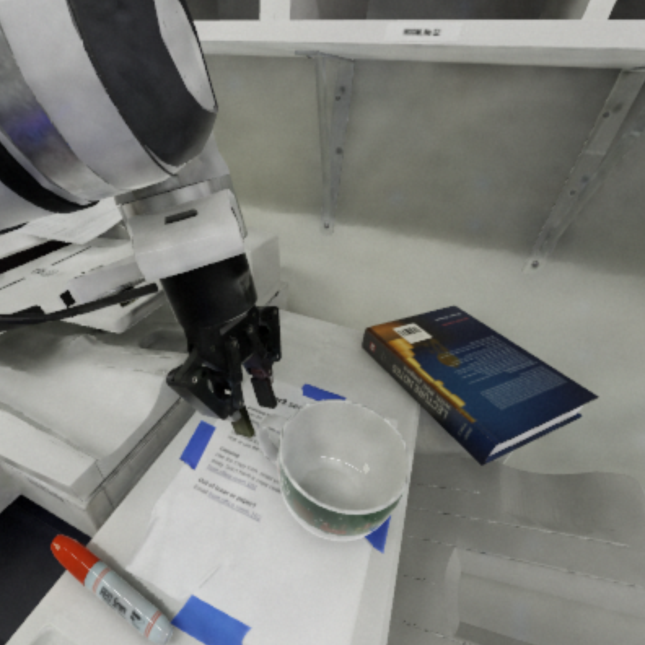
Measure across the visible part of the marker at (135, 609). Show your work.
Actual span ≈ 8.8 cm
Edge pixels: (89, 570), (169, 638)
Span in the image = sqrt((169 - 89)^2 + (638 - 570)^2) = 105 px
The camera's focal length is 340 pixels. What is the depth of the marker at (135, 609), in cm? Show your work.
Distance = focal length * actual span / span in the image = 340 * 8.8 / 105 = 28.5 cm
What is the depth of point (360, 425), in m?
0.37
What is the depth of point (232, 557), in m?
0.32
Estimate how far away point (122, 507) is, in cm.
35.7
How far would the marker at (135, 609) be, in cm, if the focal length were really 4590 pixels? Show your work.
Distance = focal length * actual span / span in the image = 4590 * 8.8 / 105 = 384.7 cm
